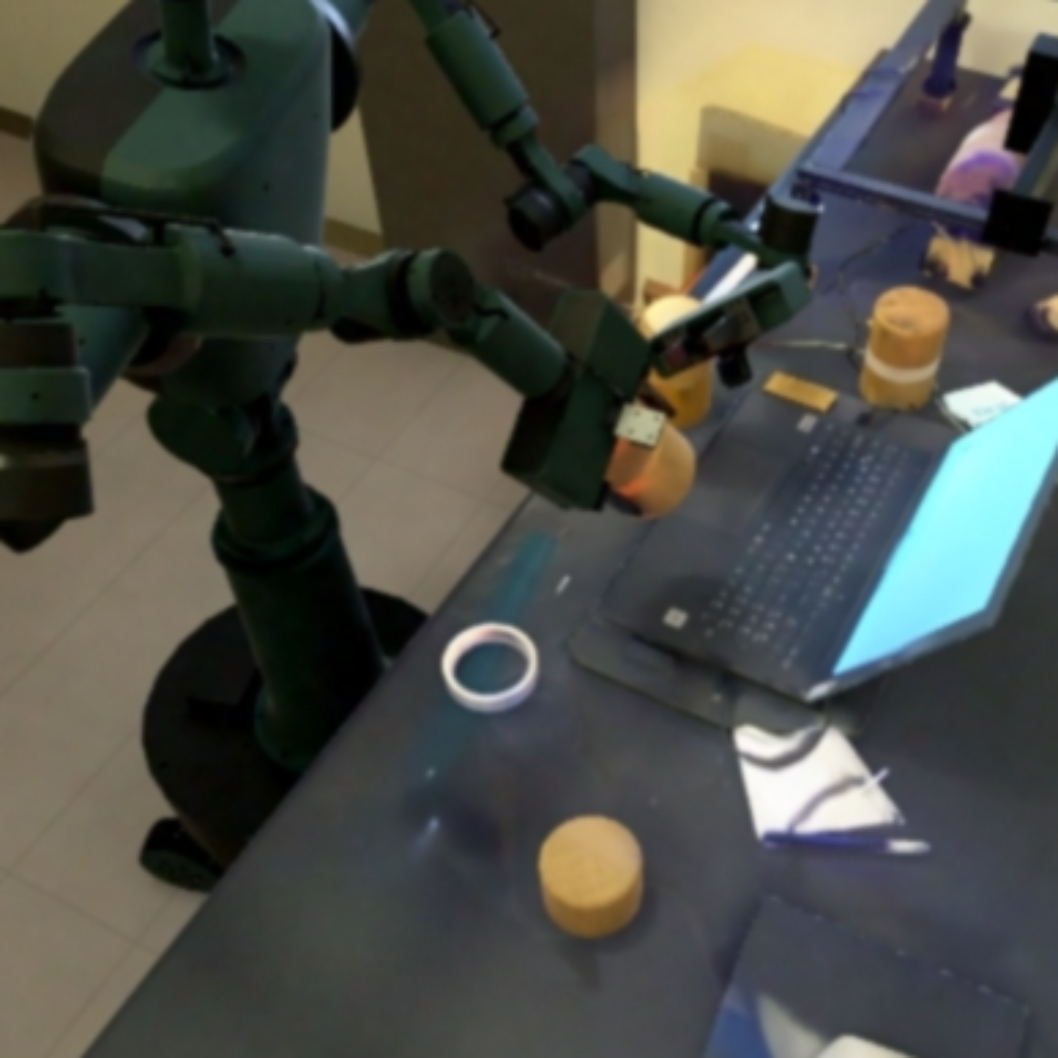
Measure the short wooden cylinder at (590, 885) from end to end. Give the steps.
Real size ≈ 10.2 cm
Edges: (590, 818), (590, 937)
Apparent size = 937 - 818 = 119 px
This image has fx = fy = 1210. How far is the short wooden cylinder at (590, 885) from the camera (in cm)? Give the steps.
Depth = focal length · real size / apparent size = 1210 · 10.2 / 119 = 103.7 cm
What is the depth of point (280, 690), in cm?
167.9
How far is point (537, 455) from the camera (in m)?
0.907
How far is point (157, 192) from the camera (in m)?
0.941
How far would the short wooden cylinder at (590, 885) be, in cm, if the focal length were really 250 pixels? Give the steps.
Depth = focal length · real size / apparent size = 250 · 10.2 / 119 = 21.4 cm
